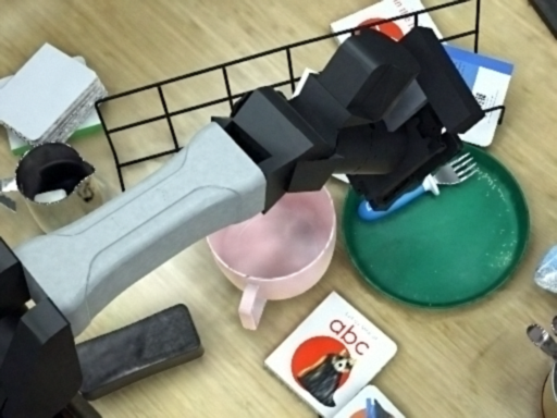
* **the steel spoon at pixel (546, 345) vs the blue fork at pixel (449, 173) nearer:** steel spoon
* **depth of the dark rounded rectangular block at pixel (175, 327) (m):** 1.22
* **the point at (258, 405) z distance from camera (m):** 1.21
